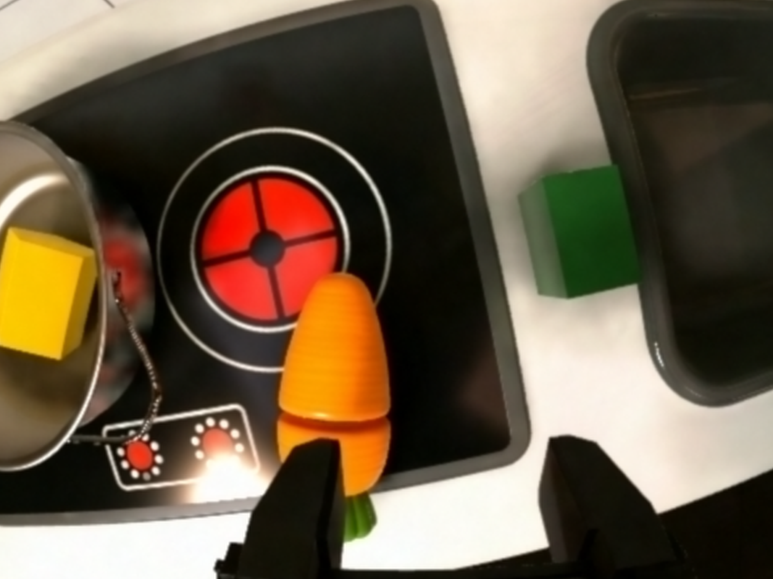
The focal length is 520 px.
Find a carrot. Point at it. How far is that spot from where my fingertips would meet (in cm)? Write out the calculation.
Where the fingertips would meet: at (444, 464), depth ≈ 13.0 cm
Carrot: at (331, 366), depth ≈ 15.3 cm
Ahead = object depth - fingertip depth = 15.3 - 13.0 = 2.3 cm
Right of the fingertips ≈ -3.2 cm
Down from the fingertips ≈ -2.3 cm
Distance = √(ahead² + right² + down²) = √(2.3² + (-3.2)² + (-2.3)²) = 4.6 cm
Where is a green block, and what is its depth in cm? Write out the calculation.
Location: (599, 257)
Edges: (565, 172), (592, 295)
Apparent size = √((592 - 565)² + (295 - 172)²) = 126 px
Real size ≈ 3.8 cm
Distance = focal length · real size / apparent size = 520 · 3.8 / 126 = 15.7 cm
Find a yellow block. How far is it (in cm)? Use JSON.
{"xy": [31, 307], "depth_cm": 15.0}
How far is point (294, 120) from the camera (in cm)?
18.3
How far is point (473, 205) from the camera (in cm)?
18.6
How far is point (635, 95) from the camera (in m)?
0.244
